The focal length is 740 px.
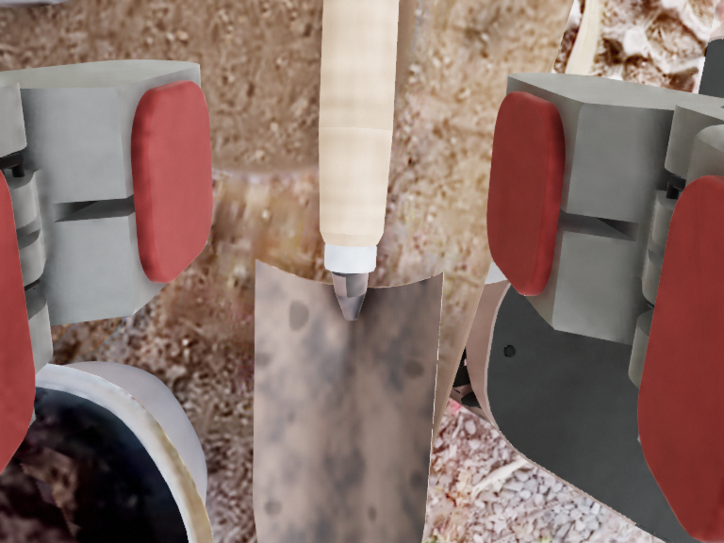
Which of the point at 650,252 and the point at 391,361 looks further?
the point at 391,361

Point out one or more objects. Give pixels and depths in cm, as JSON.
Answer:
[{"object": "metal trowel", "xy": [330, 435], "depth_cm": 24.0}]

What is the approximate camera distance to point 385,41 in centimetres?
21.2

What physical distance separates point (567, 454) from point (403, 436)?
586 mm

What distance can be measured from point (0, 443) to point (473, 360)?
76.9 centimetres

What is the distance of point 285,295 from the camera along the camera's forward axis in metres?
0.23

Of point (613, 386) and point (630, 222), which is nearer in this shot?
point (630, 222)

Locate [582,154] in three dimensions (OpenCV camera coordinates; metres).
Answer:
(0.031, -0.016, 0.103)

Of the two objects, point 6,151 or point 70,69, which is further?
point 70,69

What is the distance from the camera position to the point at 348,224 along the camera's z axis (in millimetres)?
217

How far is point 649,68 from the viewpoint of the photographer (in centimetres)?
51.3

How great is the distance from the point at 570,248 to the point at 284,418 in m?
0.15

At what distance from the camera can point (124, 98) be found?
104 millimetres

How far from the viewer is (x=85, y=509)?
195 millimetres

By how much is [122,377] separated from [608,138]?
0.16 metres

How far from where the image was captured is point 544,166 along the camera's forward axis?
10.8cm

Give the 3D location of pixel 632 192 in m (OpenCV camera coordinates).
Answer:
(0.037, -0.011, 0.102)

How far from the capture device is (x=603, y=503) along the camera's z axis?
30.32 inches
